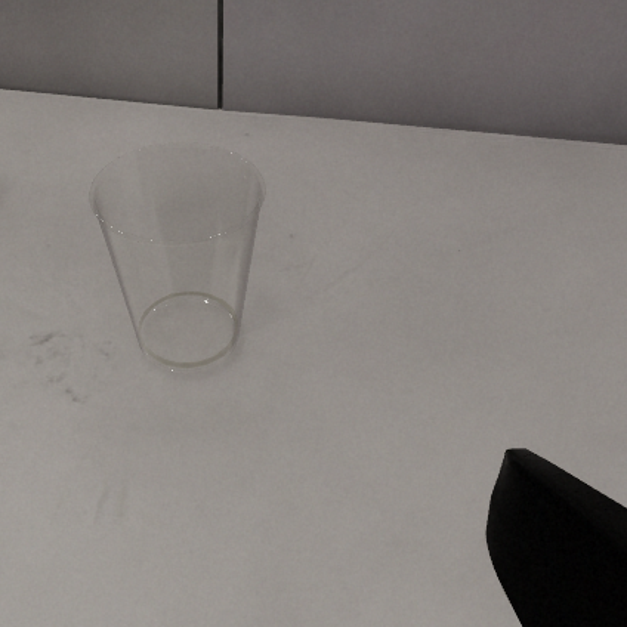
[request] Any idea how wide the transparent cup at (179,259) is? In cm, please. Roughly is fine. Tell me briefly.
[reply] 6 centimeters
[request] What's the span of the transparent cup at (179,259) along its longest direction? In cm, please. Roughly is fine. Tell me briefly.
[reply] Around 11 centimeters long.
